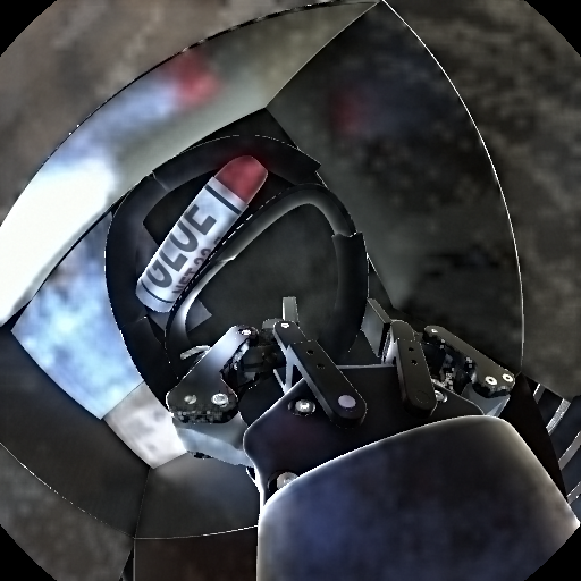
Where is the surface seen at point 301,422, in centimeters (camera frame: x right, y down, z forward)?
(0.3, 3.9, 6.9)

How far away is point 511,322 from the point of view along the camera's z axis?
10.8cm

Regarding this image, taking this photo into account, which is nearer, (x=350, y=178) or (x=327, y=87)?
(x=327, y=87)

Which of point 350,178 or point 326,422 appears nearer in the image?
point 326,422

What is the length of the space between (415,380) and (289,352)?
49mm

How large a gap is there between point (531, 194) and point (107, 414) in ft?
1.137

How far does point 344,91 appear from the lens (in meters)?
0.099

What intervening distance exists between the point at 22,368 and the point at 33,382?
0.017 metres

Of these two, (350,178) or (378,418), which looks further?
(350,178)

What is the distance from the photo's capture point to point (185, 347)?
0.648ft

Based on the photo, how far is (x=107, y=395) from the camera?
7.18 inches

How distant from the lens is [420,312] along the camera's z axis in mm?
199

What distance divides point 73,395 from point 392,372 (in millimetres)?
264

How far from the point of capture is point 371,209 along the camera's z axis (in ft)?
0.545

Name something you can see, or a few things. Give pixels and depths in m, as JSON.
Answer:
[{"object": "glue stick", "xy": [226, 192], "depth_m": 0.150}]

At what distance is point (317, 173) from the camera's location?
188 millimetres

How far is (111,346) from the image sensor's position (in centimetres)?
17.5

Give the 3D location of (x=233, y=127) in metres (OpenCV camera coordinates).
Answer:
(-0.043, -0.122, 0.163)
